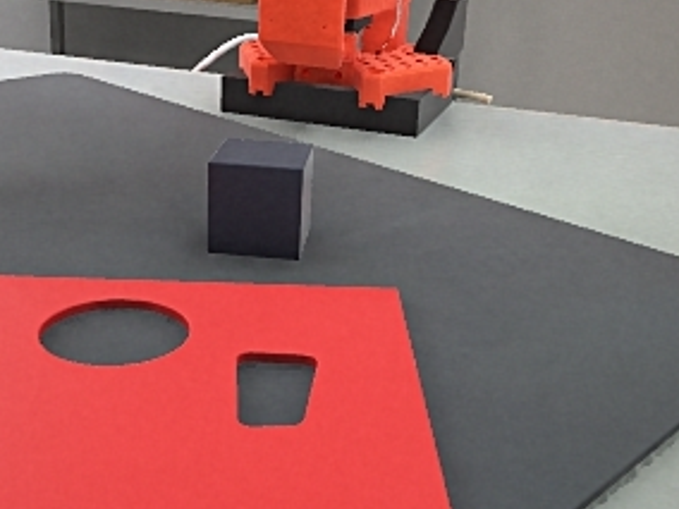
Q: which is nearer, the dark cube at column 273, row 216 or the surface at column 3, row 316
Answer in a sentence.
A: The surface at column 3, row 316 is closer.
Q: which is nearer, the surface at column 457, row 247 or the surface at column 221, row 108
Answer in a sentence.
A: The surface at column 457, row 247 is closer.
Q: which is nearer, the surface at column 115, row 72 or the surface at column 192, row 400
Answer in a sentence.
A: The surface at column 192, row 400 is closer.
